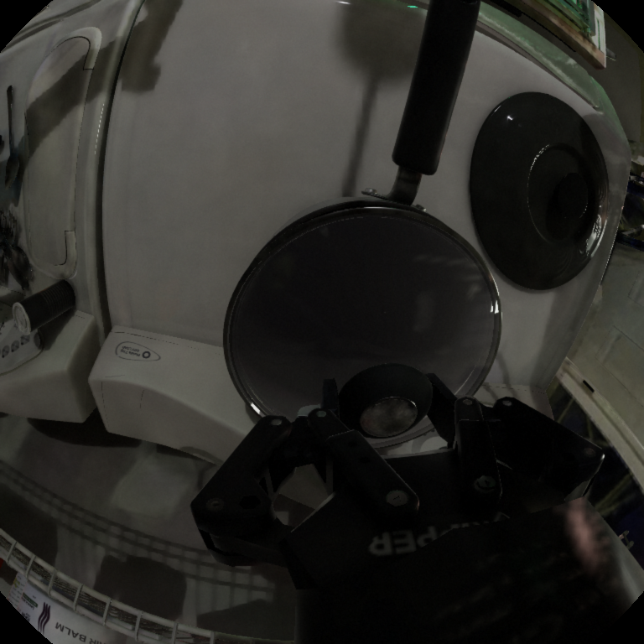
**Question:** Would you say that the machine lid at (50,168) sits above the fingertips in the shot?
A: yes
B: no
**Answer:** A

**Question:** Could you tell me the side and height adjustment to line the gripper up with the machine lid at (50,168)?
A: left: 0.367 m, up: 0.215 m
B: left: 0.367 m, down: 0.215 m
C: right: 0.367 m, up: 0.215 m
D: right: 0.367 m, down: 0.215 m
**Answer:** A

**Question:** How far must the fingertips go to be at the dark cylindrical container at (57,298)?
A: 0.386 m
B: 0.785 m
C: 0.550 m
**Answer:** A

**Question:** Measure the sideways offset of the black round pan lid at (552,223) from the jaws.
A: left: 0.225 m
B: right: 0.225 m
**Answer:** B

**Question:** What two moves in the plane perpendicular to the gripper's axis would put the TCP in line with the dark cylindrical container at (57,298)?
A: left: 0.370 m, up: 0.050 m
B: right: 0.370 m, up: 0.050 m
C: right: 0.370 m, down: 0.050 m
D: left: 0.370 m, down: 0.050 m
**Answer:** A

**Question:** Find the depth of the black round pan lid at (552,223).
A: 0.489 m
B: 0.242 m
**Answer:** B

